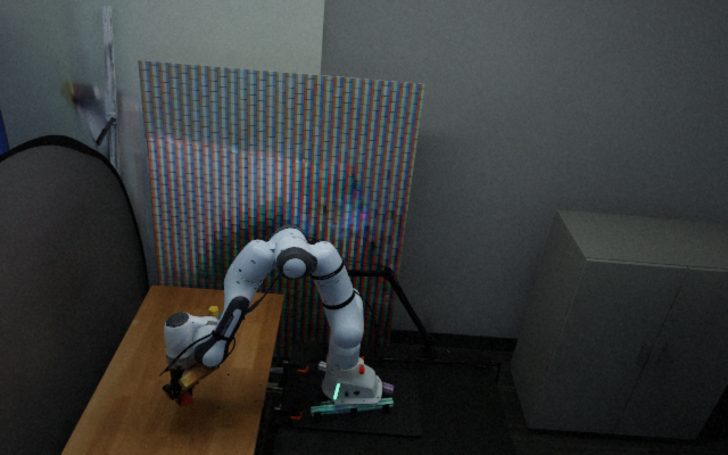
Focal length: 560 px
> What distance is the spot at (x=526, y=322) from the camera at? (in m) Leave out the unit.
3.09
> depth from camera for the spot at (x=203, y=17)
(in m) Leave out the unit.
2.49
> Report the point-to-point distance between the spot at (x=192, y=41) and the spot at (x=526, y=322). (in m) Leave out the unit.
2.22
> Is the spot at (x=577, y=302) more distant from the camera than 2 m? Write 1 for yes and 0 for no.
1
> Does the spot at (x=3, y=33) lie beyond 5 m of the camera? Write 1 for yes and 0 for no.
0
